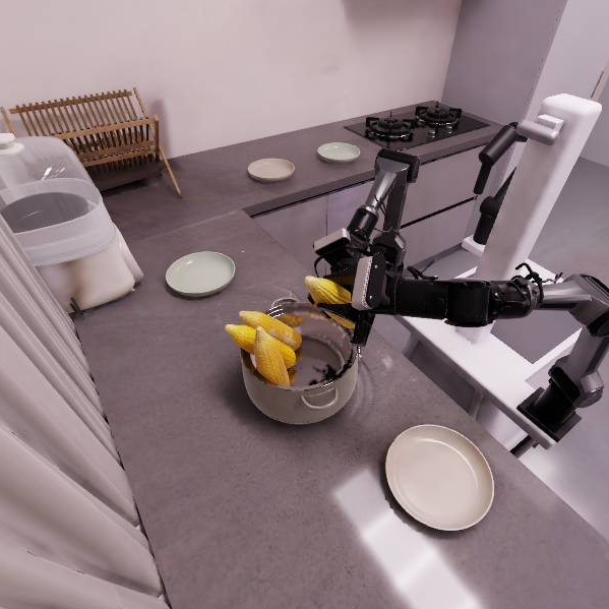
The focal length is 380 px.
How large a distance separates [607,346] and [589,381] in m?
0.104

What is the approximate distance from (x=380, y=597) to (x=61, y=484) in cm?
48.6

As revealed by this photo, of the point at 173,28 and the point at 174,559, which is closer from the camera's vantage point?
the point at 174,559

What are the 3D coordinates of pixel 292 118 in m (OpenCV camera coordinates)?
(-0.055, -0.959, 2.031)

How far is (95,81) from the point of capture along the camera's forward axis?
60.10 inches

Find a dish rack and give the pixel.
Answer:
(103,180)

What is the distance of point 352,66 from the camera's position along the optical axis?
204.9 cm

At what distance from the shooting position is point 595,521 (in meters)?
1.348

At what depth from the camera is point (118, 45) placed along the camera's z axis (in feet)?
4.934

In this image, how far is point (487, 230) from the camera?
1.372 m

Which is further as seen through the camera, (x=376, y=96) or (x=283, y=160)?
(x=376, y=96)

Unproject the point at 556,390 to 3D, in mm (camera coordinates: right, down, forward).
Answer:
(564, 195, 799)

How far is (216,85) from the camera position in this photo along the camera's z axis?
175.4cm

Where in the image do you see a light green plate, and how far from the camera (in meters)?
(190, 276), 1.164 meters

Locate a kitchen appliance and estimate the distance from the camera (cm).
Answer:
(64, 256), 92.6 cm

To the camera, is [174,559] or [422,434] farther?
[422,434]

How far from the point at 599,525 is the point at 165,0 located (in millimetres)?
2572

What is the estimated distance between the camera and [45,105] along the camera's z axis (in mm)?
1430

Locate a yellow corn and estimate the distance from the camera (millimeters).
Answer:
[338,296], 631 millimeters

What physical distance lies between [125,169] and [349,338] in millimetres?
1282

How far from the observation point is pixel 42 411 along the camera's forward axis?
18.51 inches
